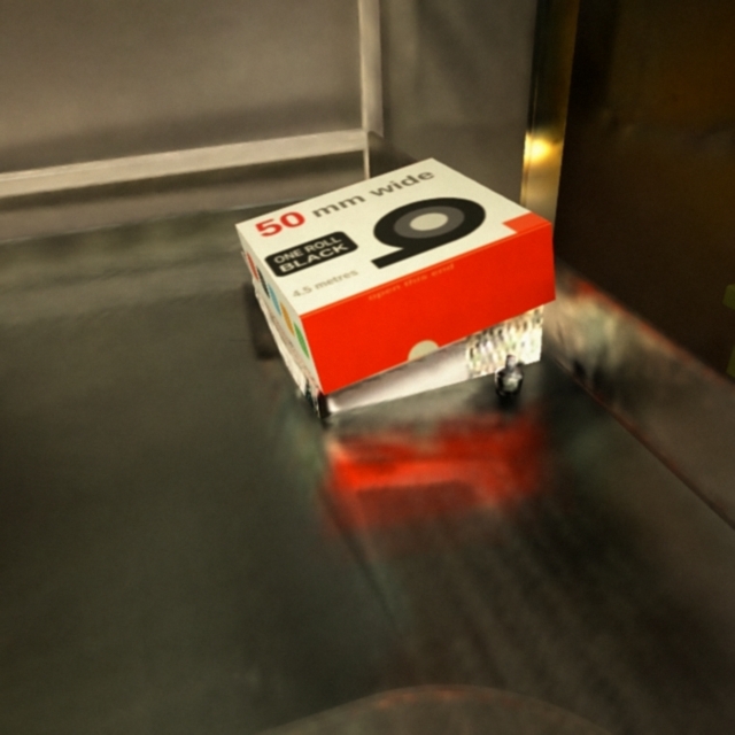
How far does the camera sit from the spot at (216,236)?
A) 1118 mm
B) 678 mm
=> B
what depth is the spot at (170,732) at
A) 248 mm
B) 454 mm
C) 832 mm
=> A
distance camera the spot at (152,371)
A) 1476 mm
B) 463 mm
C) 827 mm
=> B
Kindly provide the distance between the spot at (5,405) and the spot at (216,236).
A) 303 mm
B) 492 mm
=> A
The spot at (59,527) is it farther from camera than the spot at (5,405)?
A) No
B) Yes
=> A
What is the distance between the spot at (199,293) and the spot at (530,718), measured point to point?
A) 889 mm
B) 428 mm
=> B
